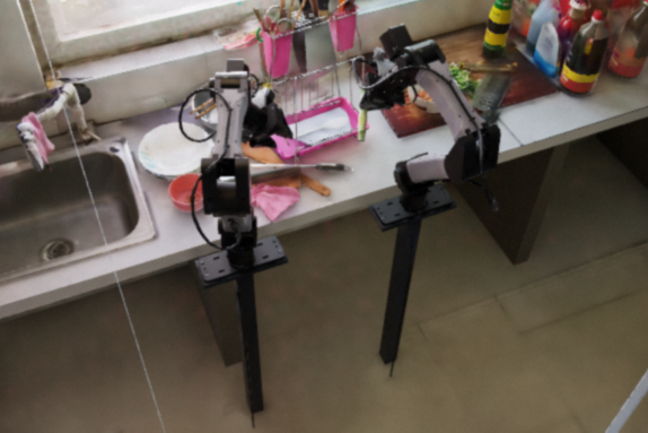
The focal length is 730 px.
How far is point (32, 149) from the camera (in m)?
1.803
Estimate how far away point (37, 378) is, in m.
2.389
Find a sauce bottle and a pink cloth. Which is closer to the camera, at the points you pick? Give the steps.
Sauce bottle: pixel (572, 75), depth ~ 212.4 cm
Pink cloth: pixel (271, 196), depth ~ 189.2 cm
Depths: 189.2 < 212.4
Answer: pink cloth
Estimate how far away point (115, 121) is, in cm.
211.9
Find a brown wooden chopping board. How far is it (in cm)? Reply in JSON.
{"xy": [527, 86], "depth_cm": 218.1}
